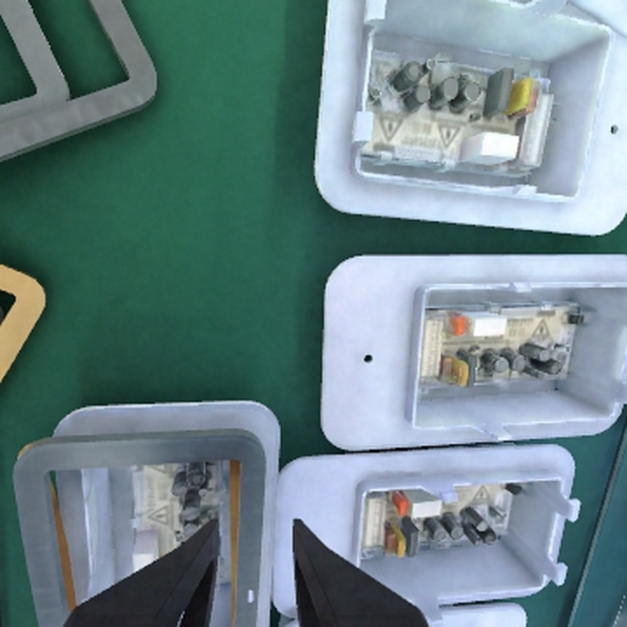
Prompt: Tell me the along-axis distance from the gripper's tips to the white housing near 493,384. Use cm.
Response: 7.4 cm

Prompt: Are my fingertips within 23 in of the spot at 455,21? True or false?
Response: true

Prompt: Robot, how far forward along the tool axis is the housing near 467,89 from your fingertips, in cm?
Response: 3.8 cm

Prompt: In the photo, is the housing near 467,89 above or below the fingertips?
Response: above

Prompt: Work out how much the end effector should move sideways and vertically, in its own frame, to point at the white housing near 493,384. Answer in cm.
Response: 14.1 cm right / 4.1 cm up

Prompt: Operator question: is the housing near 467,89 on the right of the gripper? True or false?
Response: true

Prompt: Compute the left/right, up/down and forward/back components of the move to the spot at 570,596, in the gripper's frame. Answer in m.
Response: 0.238 m right / 0.140 m down / 0.119 m forward

